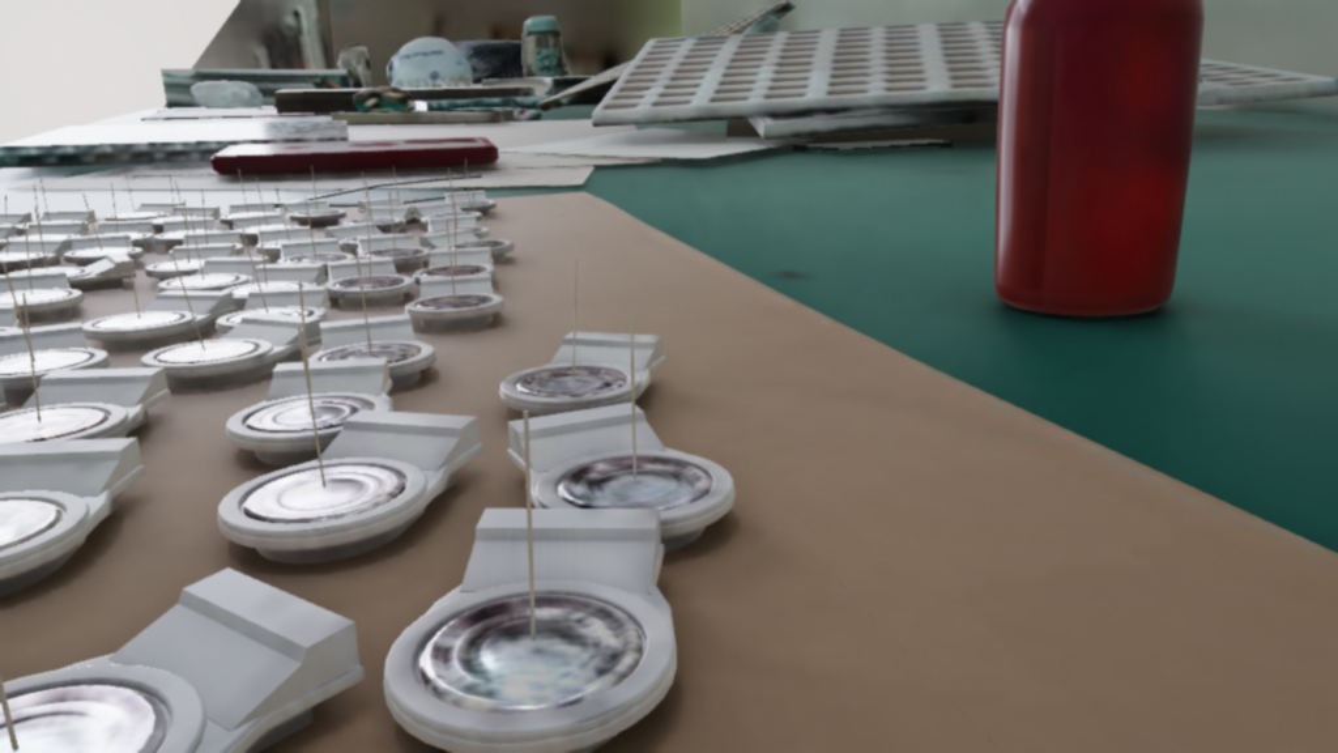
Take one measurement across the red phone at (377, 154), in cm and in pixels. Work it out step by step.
Physical size ≈ 16.2 cm
Edges: (210, 160), (497, 150)
Size in pixels = sqrt((497 - 210)^2 + (160 - 150)^2) = 287 px
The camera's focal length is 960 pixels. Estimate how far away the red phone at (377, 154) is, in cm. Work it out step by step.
Distance = focal length * physical size / size in pixels = 960 * 16.2 / 287 = 54.2 cm
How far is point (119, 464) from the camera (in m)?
0.11
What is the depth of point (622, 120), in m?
0.72
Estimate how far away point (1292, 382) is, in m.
0.15
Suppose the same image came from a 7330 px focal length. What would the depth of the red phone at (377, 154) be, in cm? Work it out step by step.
Distance = focal length * physical size / size in pixels = 7330 * 16.2 / 287 = 413.7 cm
